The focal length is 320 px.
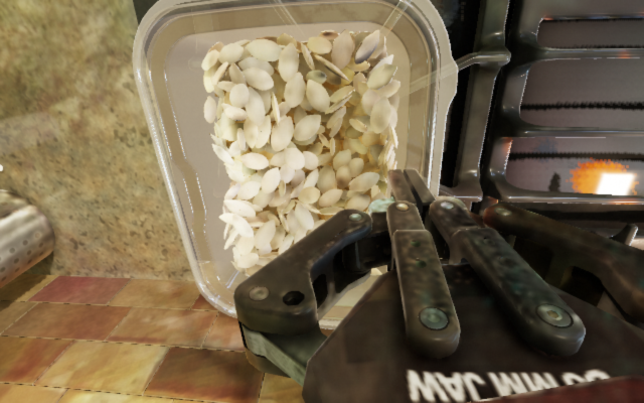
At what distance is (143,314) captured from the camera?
35.1 cm

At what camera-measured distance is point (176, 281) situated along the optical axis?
0.400 meters

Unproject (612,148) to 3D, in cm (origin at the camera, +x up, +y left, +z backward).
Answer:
(4.5, -24.8, -27.8)

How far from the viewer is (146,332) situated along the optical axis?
0.328 metres

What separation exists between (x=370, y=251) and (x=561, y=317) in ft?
0.201

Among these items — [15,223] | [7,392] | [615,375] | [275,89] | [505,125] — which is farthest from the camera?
[15,223]

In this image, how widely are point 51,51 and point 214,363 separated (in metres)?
0.319

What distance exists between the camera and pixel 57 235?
39.2cm

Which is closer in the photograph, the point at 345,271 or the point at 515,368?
the point at 515,368

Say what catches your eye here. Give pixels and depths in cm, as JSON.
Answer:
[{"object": "seeds", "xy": [361, 56], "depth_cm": 15.0}, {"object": "grate", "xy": [518, 69], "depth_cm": 23.2}]

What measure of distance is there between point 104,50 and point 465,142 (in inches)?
12.76

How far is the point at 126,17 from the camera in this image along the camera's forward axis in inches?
10.89

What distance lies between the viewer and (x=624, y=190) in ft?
0.959

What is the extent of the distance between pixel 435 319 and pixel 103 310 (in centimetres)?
40.3

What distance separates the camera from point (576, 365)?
0.217ft

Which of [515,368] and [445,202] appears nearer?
[515,368]

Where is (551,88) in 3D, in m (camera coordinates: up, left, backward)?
(0.092, -0.186, -0.263)

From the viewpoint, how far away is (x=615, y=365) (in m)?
0.066
